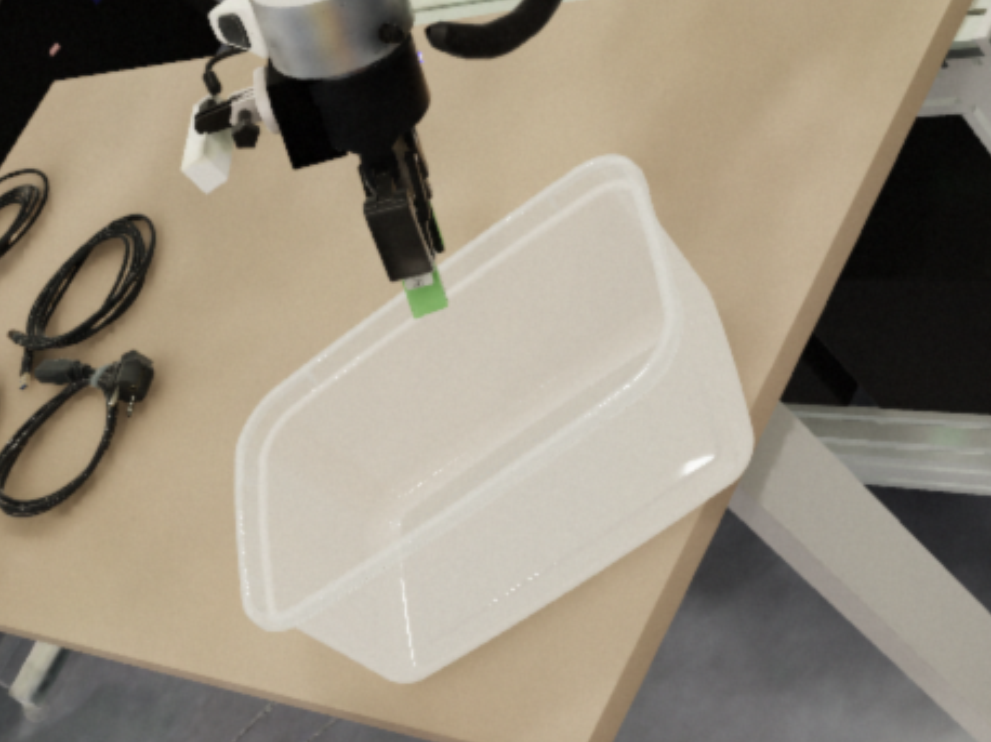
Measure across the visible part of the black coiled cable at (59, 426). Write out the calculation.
Real size ≈ 15.3 cm
Endpoints: (2, 510), (101, 366)
Size in pixels = sqrt((101 - 2)^2 + (510 - 366)^2) = 175 px
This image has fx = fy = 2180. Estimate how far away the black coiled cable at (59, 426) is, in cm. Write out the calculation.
Distance from the camera = focal length * real size / size in pixels = 2180 * 15.3 / 175 = 190.6 cm
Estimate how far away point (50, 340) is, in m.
1.953
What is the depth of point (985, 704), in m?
1.677
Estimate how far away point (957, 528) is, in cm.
235.1
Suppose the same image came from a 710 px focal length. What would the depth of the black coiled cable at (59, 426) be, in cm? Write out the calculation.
Distance from the camera = focal length * real size / size in pixels = 710 * 15.3 / 175 = 62.1 cm
